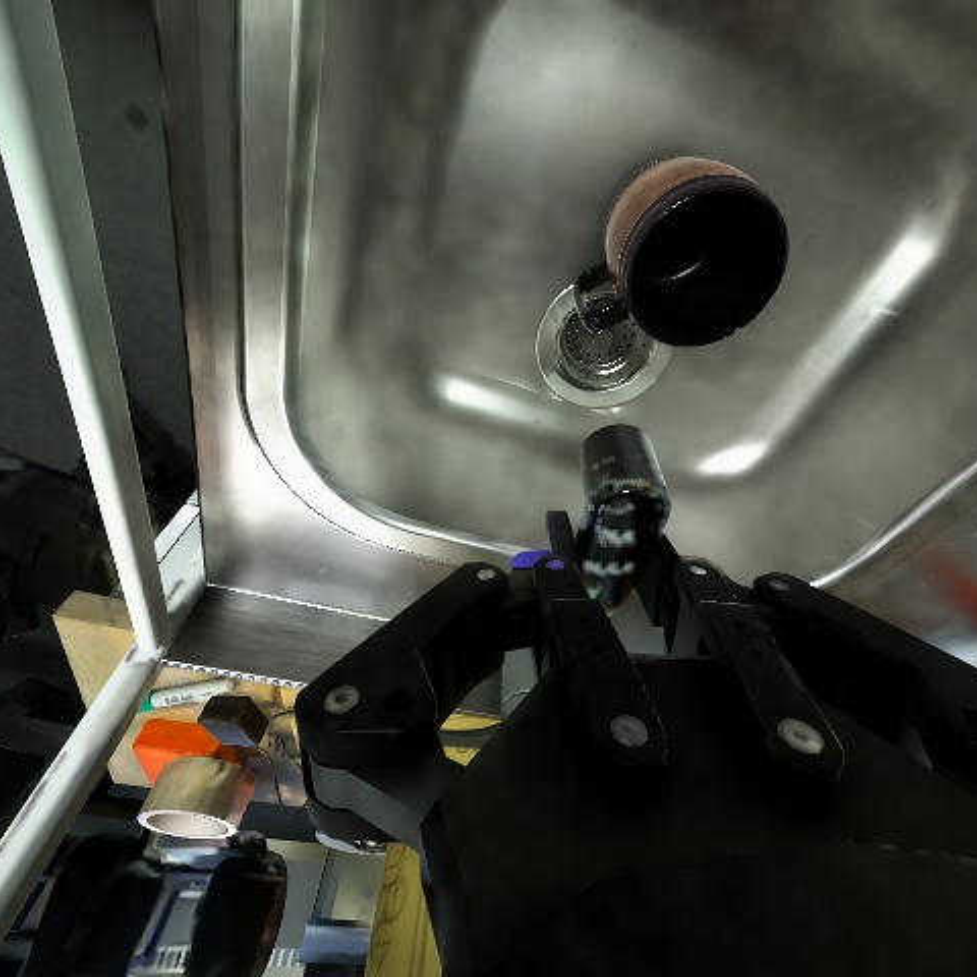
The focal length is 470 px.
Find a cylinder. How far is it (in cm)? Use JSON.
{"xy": [636, 507], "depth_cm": 12.5}
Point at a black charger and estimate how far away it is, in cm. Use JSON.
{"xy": [222, 717], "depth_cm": 45.1}
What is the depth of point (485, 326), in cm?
38.7
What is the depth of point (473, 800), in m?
0.066
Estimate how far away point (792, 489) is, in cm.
41.6
